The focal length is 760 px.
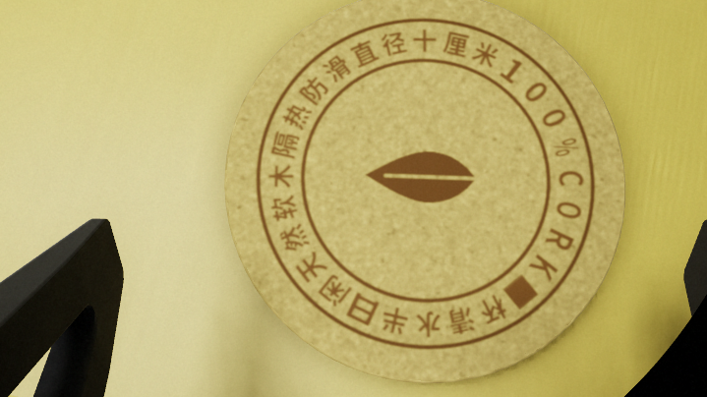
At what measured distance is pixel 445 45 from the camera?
19.4 cm

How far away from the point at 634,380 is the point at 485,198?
0.058m

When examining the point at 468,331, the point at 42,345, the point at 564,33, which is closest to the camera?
the point at 42,345

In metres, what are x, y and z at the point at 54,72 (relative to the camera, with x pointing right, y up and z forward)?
(-0.078, 0.033, 0.198)

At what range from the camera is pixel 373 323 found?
0.591ft

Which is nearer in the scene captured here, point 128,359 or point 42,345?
point 42,345

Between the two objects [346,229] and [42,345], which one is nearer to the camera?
[42,345]

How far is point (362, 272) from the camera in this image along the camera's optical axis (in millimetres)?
182

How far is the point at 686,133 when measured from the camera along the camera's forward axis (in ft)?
0.645

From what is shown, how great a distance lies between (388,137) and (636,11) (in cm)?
7.7

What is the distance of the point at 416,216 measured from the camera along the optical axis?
0.185 meters

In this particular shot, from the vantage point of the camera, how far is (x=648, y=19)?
7.97 inches

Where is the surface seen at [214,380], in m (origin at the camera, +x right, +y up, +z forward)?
(-0.034, -0.044, 0.184)

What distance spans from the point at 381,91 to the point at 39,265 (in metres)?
0.105

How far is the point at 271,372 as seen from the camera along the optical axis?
0.184 metres

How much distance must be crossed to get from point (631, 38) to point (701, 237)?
0.091 meters

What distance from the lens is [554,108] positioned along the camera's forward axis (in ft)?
0.626
